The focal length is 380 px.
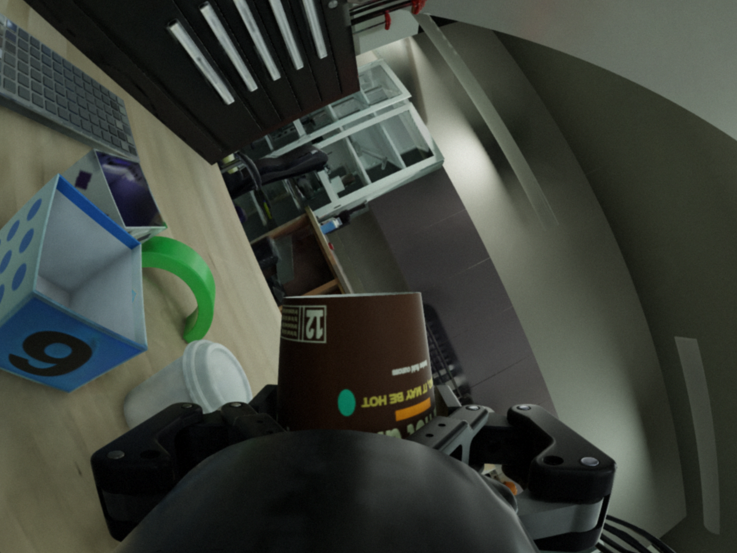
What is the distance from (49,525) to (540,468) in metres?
0.262

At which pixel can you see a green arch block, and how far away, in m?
(184,256), 0.378 m

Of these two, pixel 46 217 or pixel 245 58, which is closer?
pixel 46 217

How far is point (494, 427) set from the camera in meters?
0.123

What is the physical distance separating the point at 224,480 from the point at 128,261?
10.37 inches

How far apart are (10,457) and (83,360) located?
8.4 cm

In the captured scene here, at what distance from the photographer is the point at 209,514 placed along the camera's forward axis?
0.106ft

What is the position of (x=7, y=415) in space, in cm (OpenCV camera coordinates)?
(-22.3, 8.6, 14.5)

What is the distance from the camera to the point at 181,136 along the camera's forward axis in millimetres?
697

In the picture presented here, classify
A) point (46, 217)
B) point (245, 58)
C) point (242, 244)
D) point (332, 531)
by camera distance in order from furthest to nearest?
point (242, 244)
point (245, 58)
point (46, 217)
point (332, 531)

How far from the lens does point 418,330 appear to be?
0.150 m

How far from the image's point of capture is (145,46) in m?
0.438

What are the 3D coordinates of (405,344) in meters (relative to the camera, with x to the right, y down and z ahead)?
(0.014, 0.026, 0.142)

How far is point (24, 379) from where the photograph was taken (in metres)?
0.172

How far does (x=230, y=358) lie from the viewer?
0.309 metres

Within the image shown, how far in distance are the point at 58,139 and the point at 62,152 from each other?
1.7 centimetres

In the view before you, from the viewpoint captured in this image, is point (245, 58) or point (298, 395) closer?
point (298, 395)

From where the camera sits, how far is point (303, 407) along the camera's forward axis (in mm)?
136
